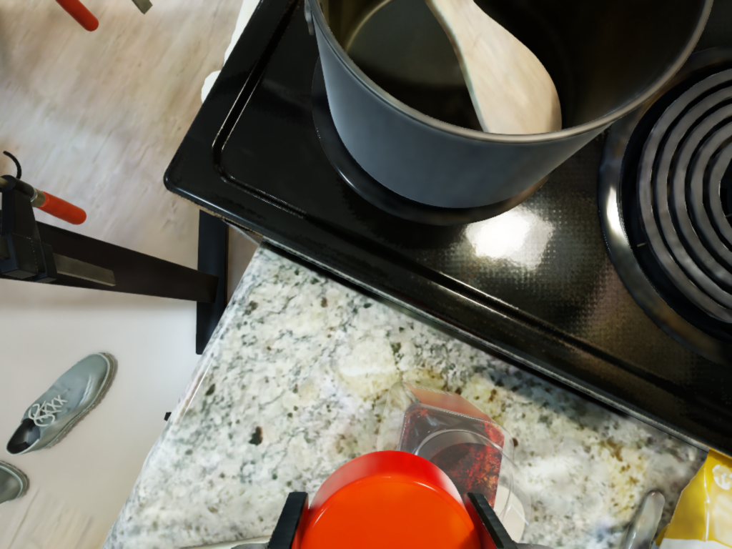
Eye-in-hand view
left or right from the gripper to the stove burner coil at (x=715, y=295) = Right
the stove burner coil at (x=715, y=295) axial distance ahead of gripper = 12 centimeters
